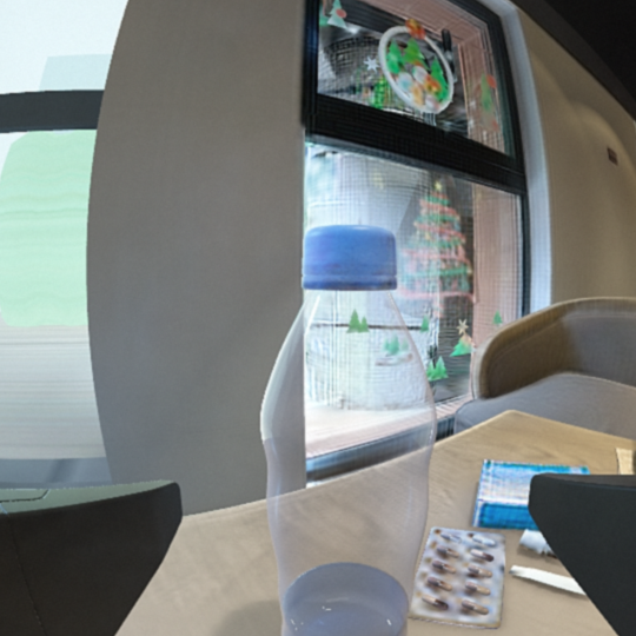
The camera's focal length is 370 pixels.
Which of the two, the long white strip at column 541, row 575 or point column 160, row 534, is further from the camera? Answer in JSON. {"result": "long white strip at column 541, row 575"}
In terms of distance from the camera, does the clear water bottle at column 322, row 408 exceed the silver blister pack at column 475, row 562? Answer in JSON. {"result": false}
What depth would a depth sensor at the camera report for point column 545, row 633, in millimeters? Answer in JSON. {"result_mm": 128}
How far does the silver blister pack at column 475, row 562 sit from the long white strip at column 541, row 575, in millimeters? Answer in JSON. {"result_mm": 49}
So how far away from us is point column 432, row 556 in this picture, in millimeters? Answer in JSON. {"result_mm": 219}
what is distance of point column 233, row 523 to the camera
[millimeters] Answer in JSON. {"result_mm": 266}
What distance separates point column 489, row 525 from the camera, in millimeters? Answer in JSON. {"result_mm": 241}
